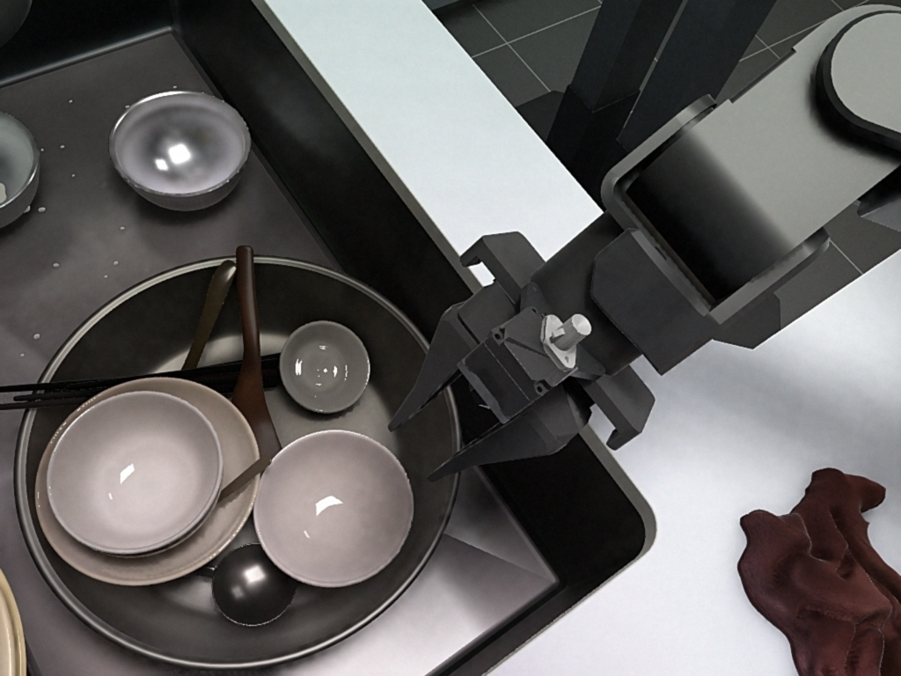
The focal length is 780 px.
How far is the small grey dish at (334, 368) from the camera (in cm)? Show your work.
Physical size ≈ 7.5 cm
Edges: (325, 321), (325, 412)
Size in pixels = 412 - 321 = 91 px
Depth = focal length × physical size / size in pixels = 780 × 7.5 / 91 = 64.3 cm
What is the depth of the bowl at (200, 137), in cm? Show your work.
Physical size ≈ 12.3 cm
Edges: (118, 117), (240, 177)
Size in pixels = √((240 - 118)² + (177 - 117)²) = 136 px
Depth = focal length × physical size / size in pixels = 780 × 12.3 / 136 = 70.5 cm
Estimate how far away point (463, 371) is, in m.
0.258
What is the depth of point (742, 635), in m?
0.433
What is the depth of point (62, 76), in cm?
76.8
